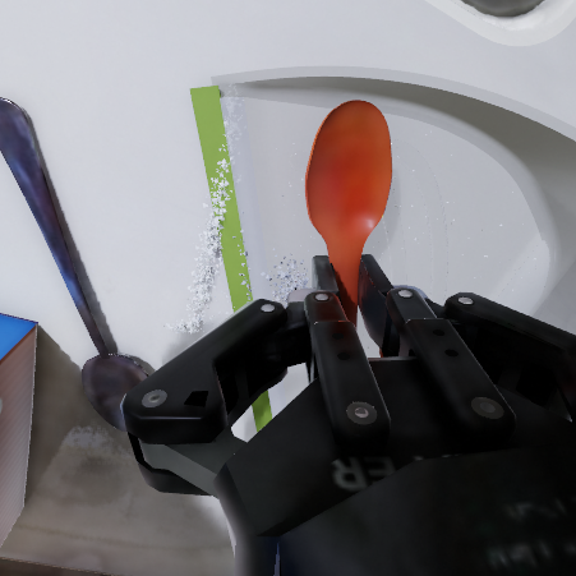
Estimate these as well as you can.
[request] How much farther than the orange spoon at (356,180) is the metal spoon at (106,369) from the camera?
[reply] 0.058 metres.
[request] How much farther than the surface at (519,416) is the surface at (53,128) from the camera?
[reply] 0.081 metres.
[request] How much farther than the surface at (468,42) is the surface at (56,425) from the camera?
[reply] 0.067 metres.
[request] How much farther than the surface at (475,507) is the surface at (385,442) from the camera?
[reply] 0.034 metres.
